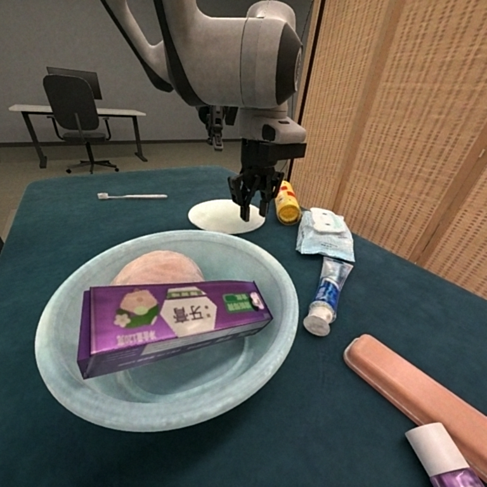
Figure out the length of the purple toothpaste box.
7.3 inches

How wide does the purple toothpaste box measure?
2.8 inches

How far does the purple toothpaste box lie from the point of view of this shot?
7.1 inches

